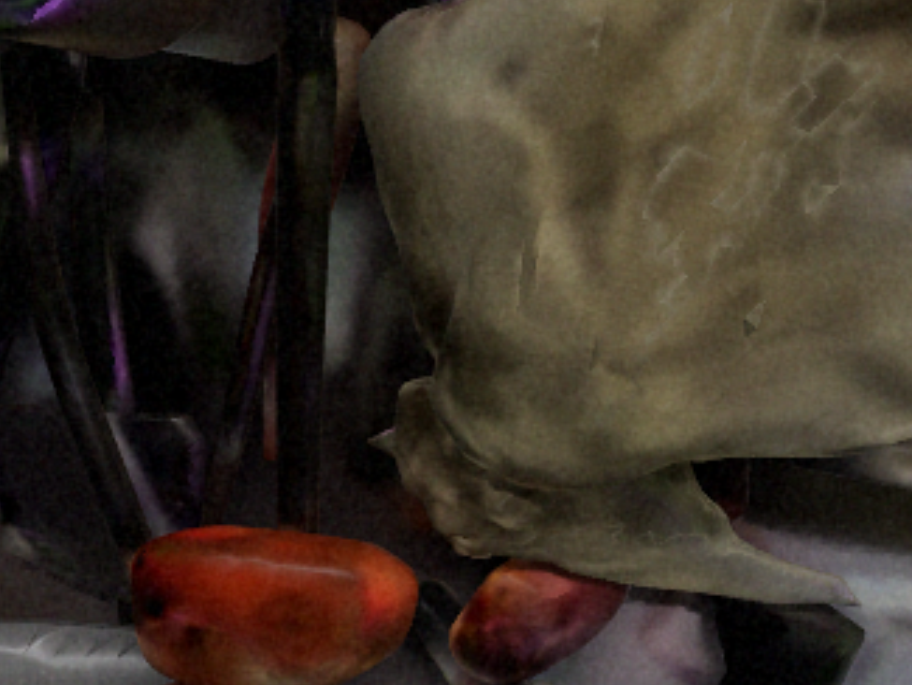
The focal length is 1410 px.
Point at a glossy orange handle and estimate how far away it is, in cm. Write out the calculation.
Position in the image: (223, 590)
Edge pixels: (132, 608), (409, 630)
Size in the image = sqrt((409 - 132)**2 + (630 - 608)**2) = 278 px
Actual size ~ 2.6 cm
Distance = focal length * actual size / size in the image = 1410 * 2.6 / 278 = 13.2 cm
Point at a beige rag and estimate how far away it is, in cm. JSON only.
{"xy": [809, 63], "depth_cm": 10.4}
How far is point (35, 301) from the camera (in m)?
0.128
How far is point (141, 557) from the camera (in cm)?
13.2
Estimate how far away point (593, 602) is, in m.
0.141
